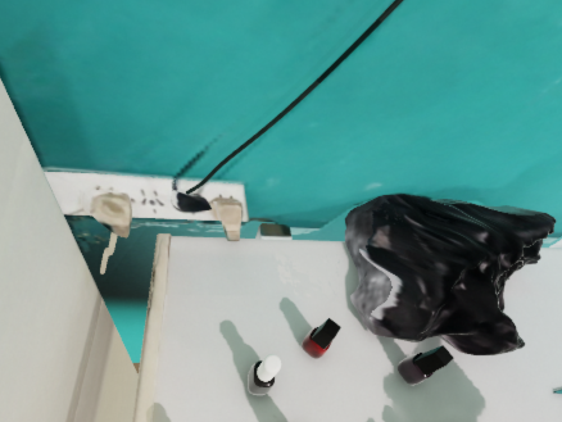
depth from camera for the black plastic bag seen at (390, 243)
approx. 490 mm
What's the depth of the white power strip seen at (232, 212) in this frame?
approx. 463 mm
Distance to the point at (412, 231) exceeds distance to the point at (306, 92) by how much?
approx. 152 mm
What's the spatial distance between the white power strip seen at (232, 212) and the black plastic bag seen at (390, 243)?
approx. 230 mm
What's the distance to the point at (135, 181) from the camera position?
approx. 443 mm
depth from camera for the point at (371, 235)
approx. 502 mm
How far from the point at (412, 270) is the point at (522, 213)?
approx. 193 mm
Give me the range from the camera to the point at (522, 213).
approx. 492 mm
